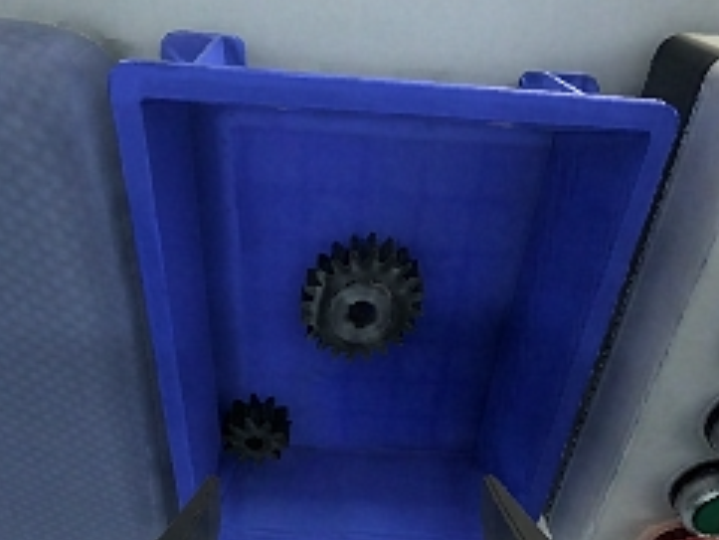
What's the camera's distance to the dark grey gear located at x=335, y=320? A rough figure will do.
Approximately 23 cm

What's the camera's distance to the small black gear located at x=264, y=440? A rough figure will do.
Approximately 26 cm

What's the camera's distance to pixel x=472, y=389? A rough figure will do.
Approximately 27 cm

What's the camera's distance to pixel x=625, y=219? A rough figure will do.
Approximately 18 cm

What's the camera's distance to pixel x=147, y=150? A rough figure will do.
Approximately 17 cm

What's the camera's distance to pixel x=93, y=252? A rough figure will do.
Approximately 19 cm

